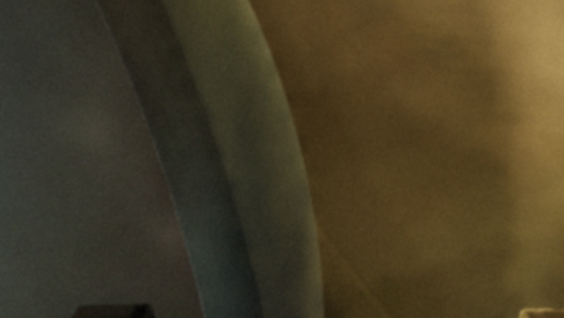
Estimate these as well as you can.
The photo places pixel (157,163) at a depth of 4.7 inches.
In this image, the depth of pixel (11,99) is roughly 5.1 inches.
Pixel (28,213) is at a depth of 5.3 inches.
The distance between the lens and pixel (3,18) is 5.0 inches.
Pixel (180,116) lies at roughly 1.9 inches from the camera.
